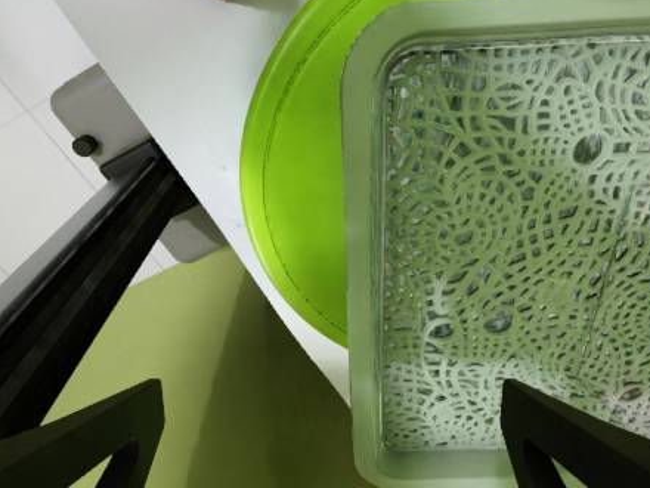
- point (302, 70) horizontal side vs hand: Left.
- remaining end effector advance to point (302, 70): 0.149 m.
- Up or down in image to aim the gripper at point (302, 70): Up.
